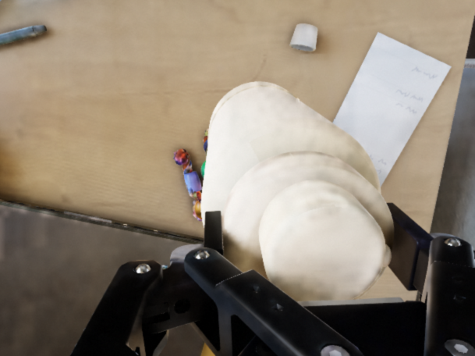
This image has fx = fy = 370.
Prompt: How far forward of the tool tip is the small tube cap seen at 303,40, along the tool axis? (in mm) Spell it out.
Response: Two hundred forty-one millimetres

Prompt: Determine the vertical component, in the gripper camera image, of the white paper slip's offset from the gripper's pointing line. (in mm) Spell it out.
Response: Up ten millimetres

Prompt: quick check: the white paper slip left or right of the tool tip
Response: Right

Prompt: How far must I translate sideways so my jaws align with the small tube cap seen at 303,40? (in mm) Spell it out.
Response: Right fifty-two millimetres

Prompt: What's the approach-axis offset to the pen from the fingertips? (in mm) Spell it out.
Response: Two hundred fifty-five millimetres

